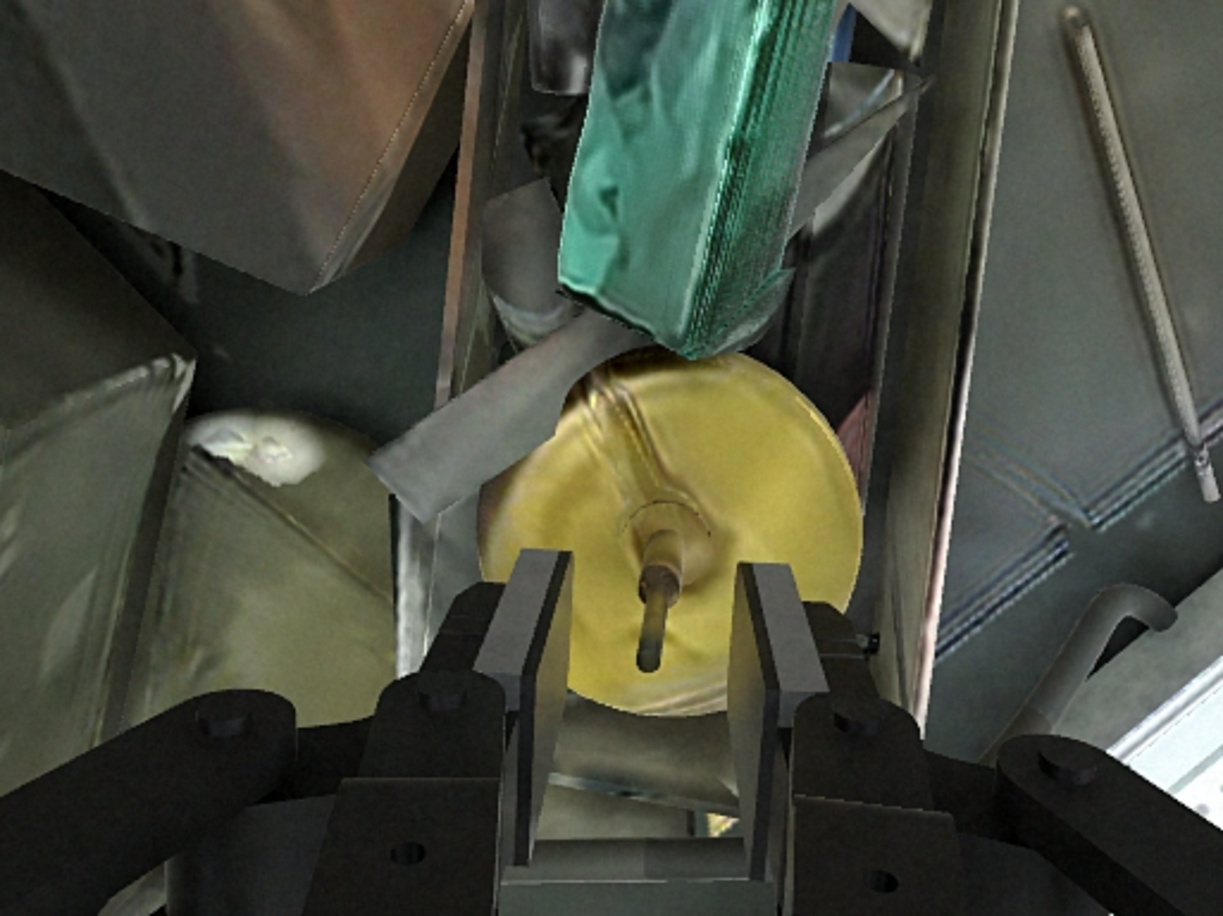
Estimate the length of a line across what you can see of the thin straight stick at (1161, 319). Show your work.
True span: about 9.8 cm
Opposite edges: (1080, 26), (1211, 500)
Span in pixels = sqrt((1211 - 1080)^2 + (500 - 26)^2) = 492 px
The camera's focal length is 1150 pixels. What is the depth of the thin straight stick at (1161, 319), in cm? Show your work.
Depth = focal length * true span / span in pixels = 1150 * 9.8 / 492 = 22.9 cm
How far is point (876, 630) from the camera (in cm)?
21.7
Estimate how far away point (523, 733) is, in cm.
11.8
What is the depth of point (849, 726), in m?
0.11
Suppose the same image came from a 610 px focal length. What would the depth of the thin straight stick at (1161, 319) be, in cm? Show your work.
Depth = focal length * true span / span in pixels = 610 * 9.8 / 492 = 12.2 cm
